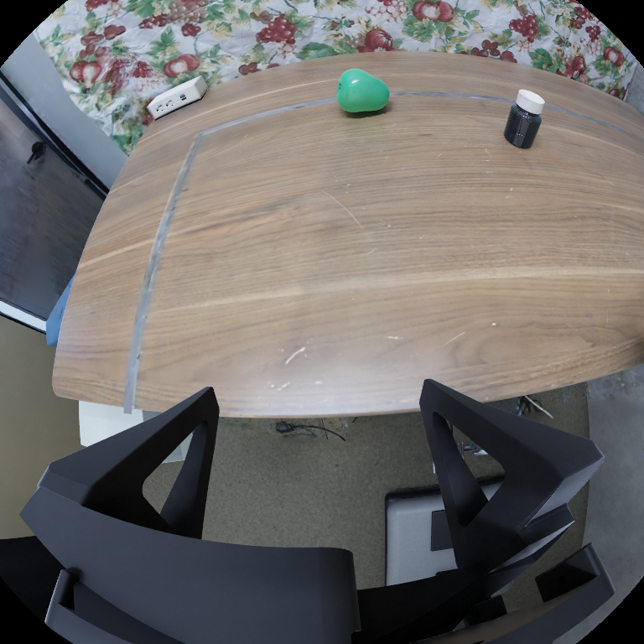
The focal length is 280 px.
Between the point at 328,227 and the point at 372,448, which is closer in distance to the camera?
the point at 328,227

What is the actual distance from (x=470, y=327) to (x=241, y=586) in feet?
0.779

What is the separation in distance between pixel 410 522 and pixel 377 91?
103.8cm

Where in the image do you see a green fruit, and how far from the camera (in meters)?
[358,98], 0.295 meters

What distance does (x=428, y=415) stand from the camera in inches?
4.23

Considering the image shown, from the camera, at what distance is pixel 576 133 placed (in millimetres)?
272

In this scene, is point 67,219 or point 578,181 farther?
point 67,219

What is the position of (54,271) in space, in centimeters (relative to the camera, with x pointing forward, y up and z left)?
(109.3, 29.3, 154.8)

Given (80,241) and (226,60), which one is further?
(80,241)

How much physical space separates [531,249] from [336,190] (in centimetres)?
21.9

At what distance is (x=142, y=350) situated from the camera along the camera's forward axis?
27.0cm

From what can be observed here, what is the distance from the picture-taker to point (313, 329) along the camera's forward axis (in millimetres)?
242

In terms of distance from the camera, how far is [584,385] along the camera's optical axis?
85.8 cm

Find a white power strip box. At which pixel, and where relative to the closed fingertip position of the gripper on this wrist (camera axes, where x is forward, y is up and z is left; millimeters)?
(175, 96), offset (332, 558, 340)

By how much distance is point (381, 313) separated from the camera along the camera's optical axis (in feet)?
0.774

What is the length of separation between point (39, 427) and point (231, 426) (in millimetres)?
1083

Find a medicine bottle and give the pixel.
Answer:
(523, 125)

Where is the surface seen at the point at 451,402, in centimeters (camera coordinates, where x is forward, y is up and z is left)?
(8.8, -2.8, -4.5)

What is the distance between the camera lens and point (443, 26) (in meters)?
0.343

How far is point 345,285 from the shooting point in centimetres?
25.0
